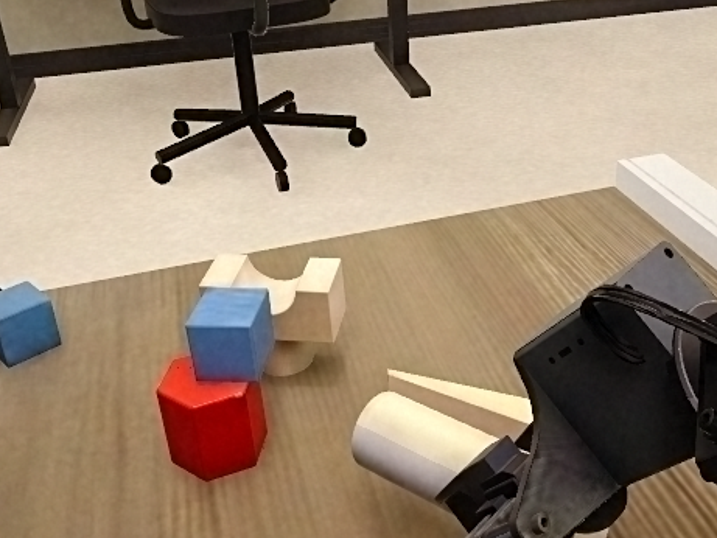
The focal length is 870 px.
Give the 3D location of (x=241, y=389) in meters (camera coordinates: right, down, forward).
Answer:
(-0.048, 0.050, 0.363)

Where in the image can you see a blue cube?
[5,324]

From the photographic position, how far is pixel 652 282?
214mm

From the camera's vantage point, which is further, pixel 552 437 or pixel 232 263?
pixel 232 263

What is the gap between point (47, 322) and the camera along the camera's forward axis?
0.464 meters

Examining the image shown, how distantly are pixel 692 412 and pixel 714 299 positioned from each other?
0.120ft

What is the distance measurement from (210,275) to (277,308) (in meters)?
0.035

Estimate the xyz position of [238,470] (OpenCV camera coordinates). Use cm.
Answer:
(-5.1, 8.7, 37.7)

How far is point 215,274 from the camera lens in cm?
41.0

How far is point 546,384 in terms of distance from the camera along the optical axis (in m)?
0.236

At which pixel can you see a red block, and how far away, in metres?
[235, 417], 0.365 metres

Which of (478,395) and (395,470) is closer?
(395,470)

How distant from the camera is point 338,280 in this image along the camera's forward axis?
0.410 m

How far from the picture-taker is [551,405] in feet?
0.776

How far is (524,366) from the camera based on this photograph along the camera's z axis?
239mm

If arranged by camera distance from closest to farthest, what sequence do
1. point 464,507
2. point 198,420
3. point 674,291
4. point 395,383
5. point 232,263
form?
point 674,291 < point 464,507 < point 198,420 < point 395,383 < point 232,263

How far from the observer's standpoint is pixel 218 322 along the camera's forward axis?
356 millimetres

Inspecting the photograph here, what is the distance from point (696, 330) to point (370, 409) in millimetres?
148
